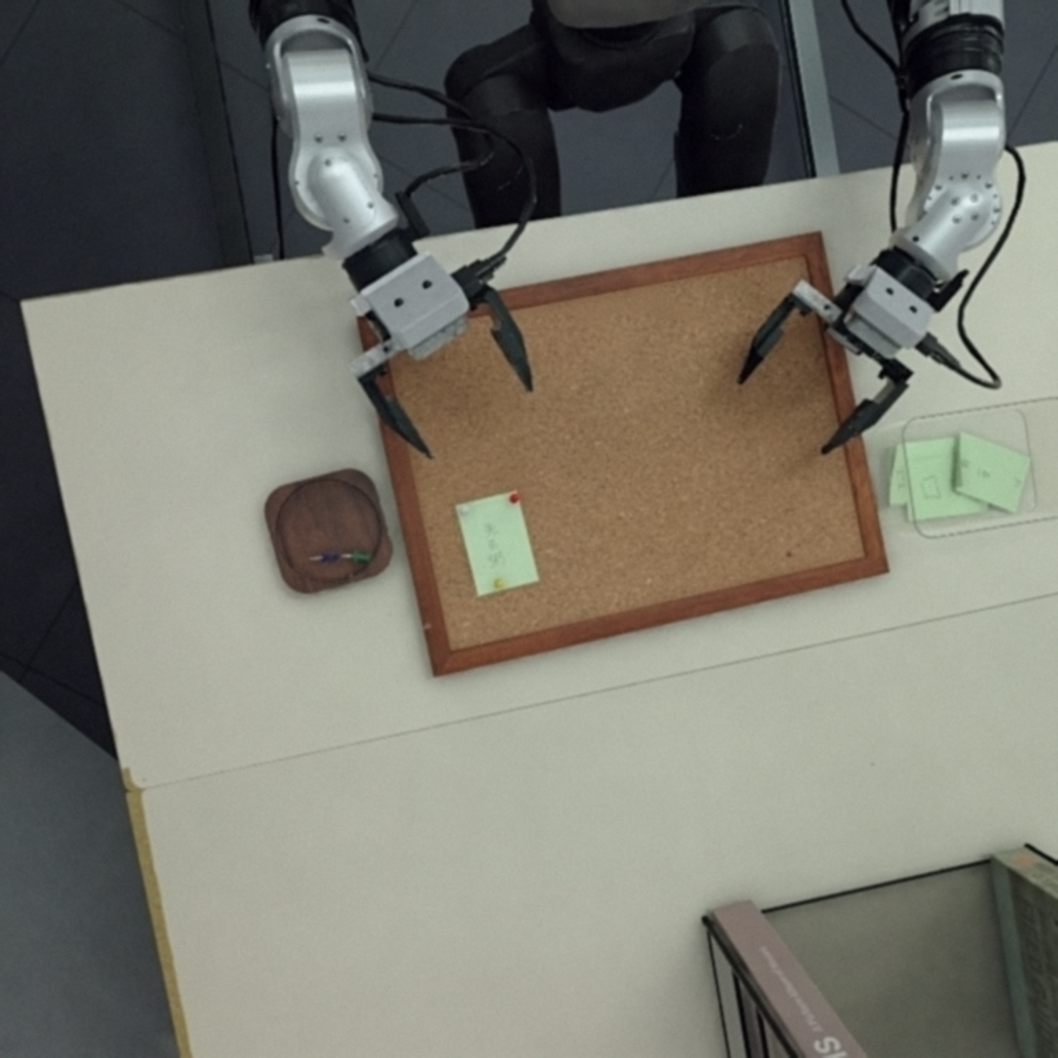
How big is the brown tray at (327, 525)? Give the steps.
True size ≈ 9.1 cm
Edges: (272, 545), (384, 515)
Size in the image = √((384 − 272)² + (545 − 515)²) = 116 px
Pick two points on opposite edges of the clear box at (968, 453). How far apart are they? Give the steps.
True size ≈ 10.2 cm
Edges: (962, 410), (980, 531)
Size in the image = √((980 − 962)² + (531 − 410)²) = 122 px
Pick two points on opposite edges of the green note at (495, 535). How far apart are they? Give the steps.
True size ≈ 7.5 cm
Edges: (486, 498), (508, 587)
Size in the image = √((508 − 486)² + (587 − 498)²) = 92 px
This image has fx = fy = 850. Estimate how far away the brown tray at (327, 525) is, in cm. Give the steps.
Depth = focal length × true size / size in the image = 850 × 9.1 / 116 = 66.7 cm
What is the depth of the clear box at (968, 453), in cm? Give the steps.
Depth = focal length × true size / size in the image = 850 × 10.2 / 122 = 71.1 cm
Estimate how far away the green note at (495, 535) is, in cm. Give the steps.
Depth = focal length × true size / size in the image = 850 × 7.5 / 92 = 69.3 cm
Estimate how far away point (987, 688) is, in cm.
75.9
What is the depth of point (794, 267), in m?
0.73
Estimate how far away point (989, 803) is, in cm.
76.0
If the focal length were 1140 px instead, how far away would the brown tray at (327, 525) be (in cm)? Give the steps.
Depth = focal length × true size / size in the image = 1140 × 9.1 / 116 = 89.4 cm
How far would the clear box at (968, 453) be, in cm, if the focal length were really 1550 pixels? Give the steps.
Depth = focal length × true size / size in the image = 1550 × 10.2 / 122 = 129.6 cm
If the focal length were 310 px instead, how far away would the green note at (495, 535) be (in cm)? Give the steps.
Depth = focal length × true size / size in the image = 310 × 7.5 / 92 = 25.3 cm
